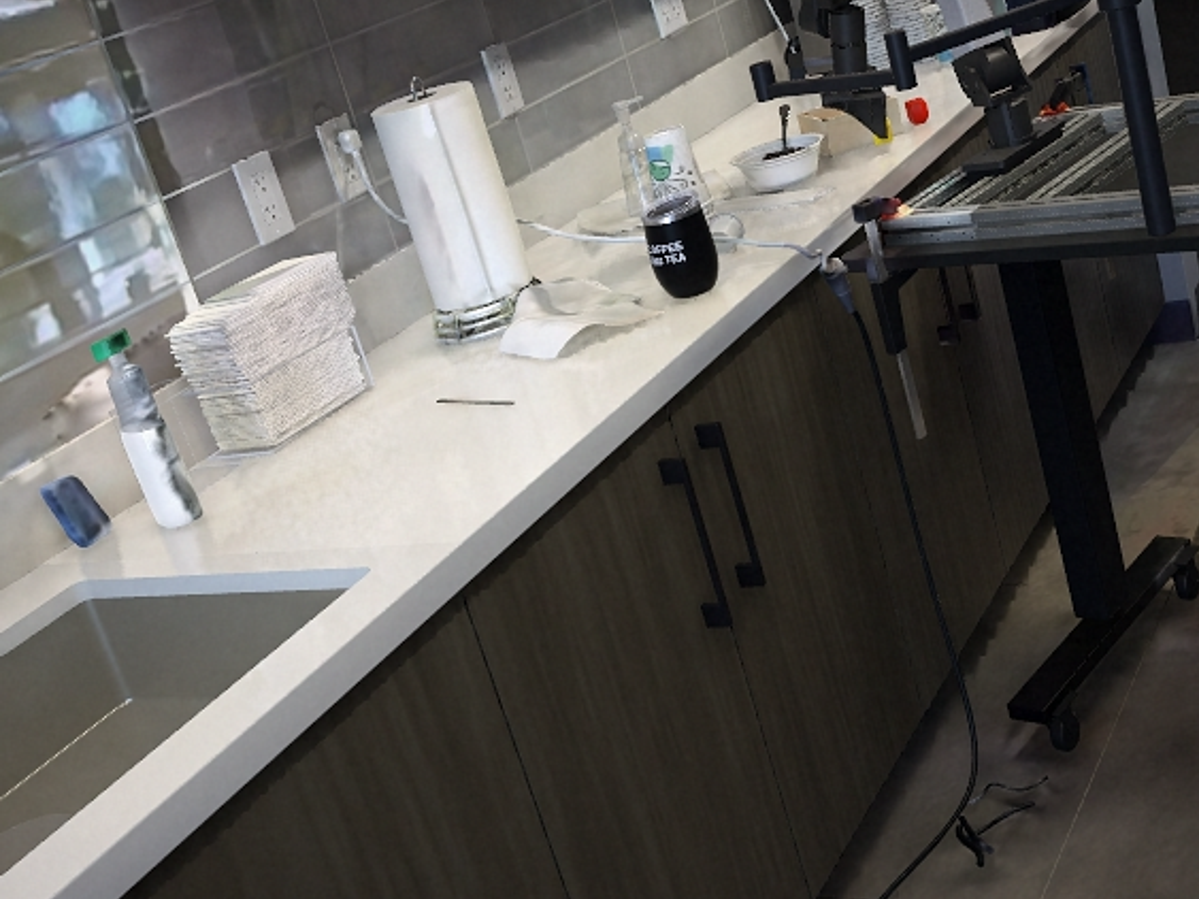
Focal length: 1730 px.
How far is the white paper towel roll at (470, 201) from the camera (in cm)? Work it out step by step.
Actual size ~ 14.0 cm
Opposite edges: (406, 220), (506, 191)
Apparent size = sqrt((506 - 406)**2 + (220 - 191)**2) = 104 px
Distance from the camera = focal length * actual size / apparent size = 1730 * 14.0 / 104 = 232.9 cm
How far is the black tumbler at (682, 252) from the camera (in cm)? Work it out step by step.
Actual size ~ 11.2 cm
Opposite edges: (668, 217), (700, 296)
Apparent size = sqrt((700 - 668)**2 + (296 - 217)**2) = 85 px
Distance from the camera = focal length * actual size / apparent size = 1730 * 11.2 / 85 = 228.0 cm
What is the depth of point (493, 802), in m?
1.68
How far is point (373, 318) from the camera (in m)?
2.48
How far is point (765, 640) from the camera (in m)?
2.19
